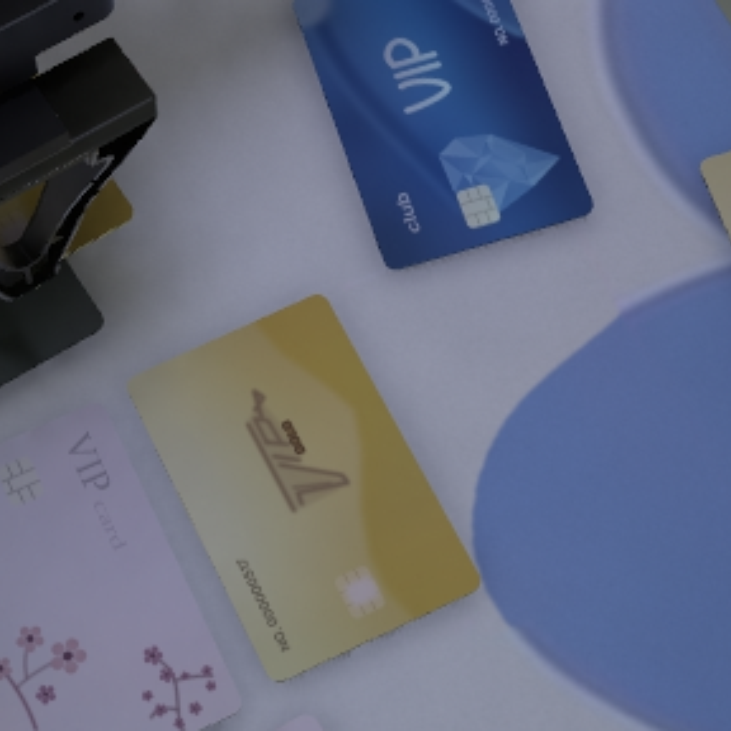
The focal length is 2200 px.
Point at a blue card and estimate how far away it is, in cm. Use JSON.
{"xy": [493, 163], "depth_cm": 55.5}
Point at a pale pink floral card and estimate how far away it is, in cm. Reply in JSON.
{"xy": [130, 633], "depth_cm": 51.1}
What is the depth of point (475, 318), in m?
0.540
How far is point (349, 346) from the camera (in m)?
0.537
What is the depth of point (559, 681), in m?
0.499
